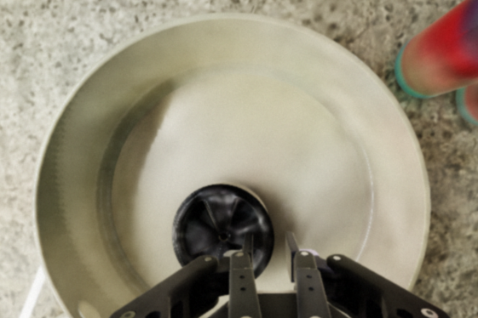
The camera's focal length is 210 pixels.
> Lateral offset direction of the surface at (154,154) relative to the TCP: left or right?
Left.
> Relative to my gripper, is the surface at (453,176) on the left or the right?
Right.
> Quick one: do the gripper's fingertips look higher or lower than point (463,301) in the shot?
Higher.
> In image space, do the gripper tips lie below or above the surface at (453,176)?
Below.
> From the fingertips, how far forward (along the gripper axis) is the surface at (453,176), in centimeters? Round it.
4 cm.
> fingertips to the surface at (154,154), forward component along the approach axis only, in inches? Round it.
1 in.
